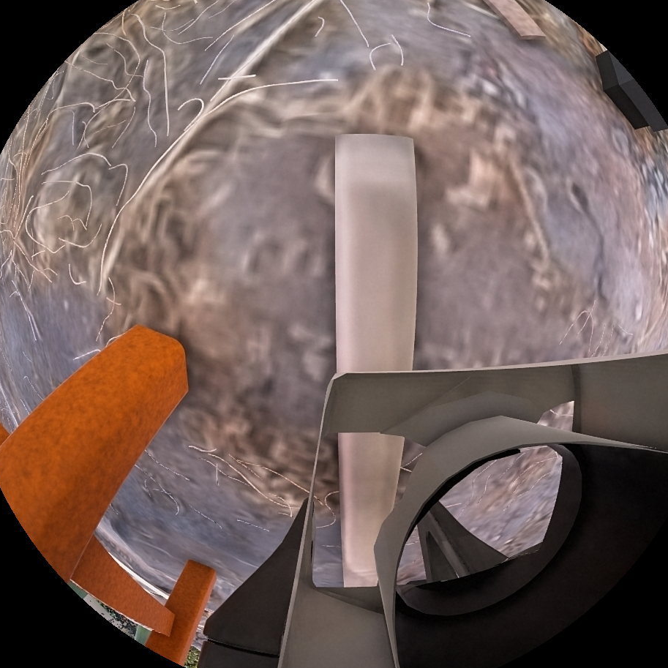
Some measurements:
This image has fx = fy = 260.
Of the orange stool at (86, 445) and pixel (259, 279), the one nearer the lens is the orange stool at (86, 445).
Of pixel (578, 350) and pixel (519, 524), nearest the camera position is pixel (578, 350).
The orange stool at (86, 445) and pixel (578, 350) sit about 21 cm from each other.
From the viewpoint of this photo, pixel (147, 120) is 8 cm away.
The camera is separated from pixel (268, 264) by 9 cm.
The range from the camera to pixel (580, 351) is 10 cm.
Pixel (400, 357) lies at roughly 9 cm from the camera.
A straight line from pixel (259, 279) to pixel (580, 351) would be 17 cm long.
